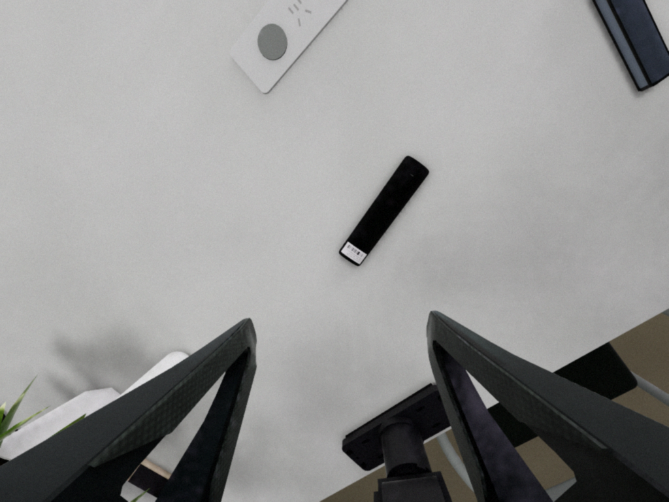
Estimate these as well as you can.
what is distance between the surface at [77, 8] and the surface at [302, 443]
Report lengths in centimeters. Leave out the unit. 69.0
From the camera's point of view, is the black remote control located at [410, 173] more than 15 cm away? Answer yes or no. yes
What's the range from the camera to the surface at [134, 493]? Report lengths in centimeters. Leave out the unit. 44.2
